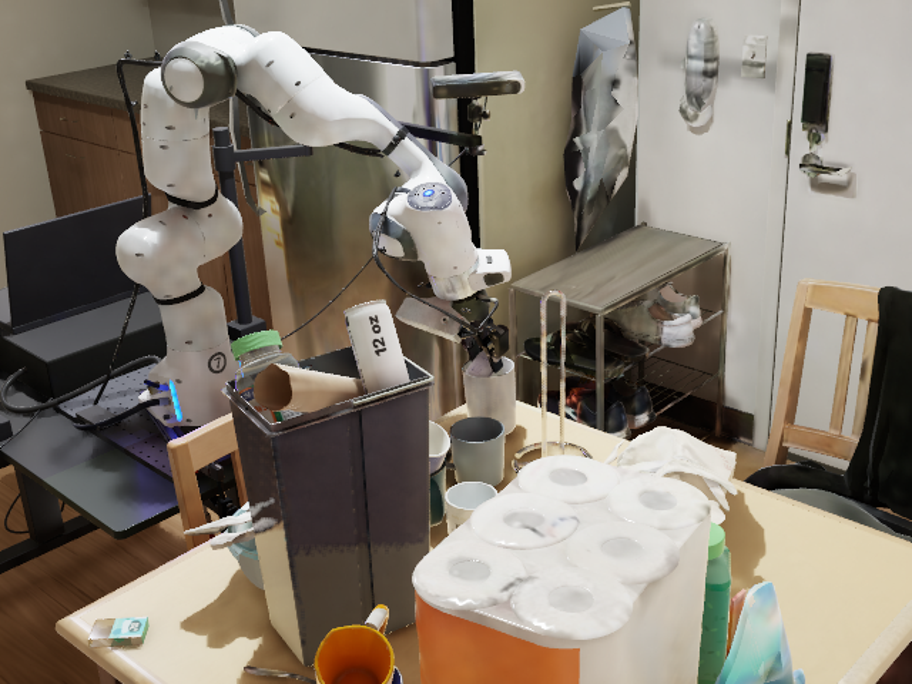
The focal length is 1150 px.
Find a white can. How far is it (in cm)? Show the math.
Pixel: (386, 369)
Edge pixels: (353, 352), (398, 339)
Size in the image = √((398 − 353)² + (352 − 339)²) = 47 px
True size ≈ 5.8 cm
Depth = focal length × true size ÷ size in the image = 1150 × 5.8 ÷ 47 = 141.9 cm
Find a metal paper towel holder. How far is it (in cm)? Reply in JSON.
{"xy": [543, 345], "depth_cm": 179.1}
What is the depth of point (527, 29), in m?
2.925
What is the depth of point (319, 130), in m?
1.778
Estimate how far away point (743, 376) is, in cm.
341.9
